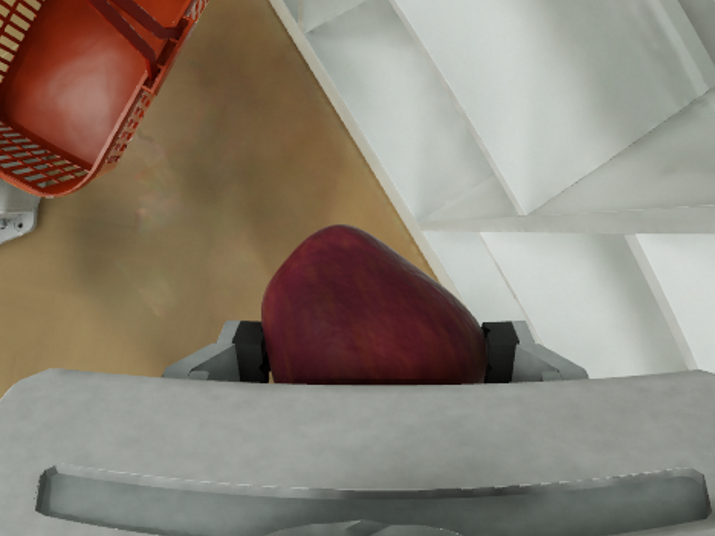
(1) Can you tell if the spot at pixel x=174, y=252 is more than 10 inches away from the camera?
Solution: Yes
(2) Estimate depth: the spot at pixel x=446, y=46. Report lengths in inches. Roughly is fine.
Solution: 14 inches
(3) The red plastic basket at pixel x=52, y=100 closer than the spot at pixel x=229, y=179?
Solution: Yes
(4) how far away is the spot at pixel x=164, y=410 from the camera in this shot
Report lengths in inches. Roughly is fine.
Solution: 5 inches
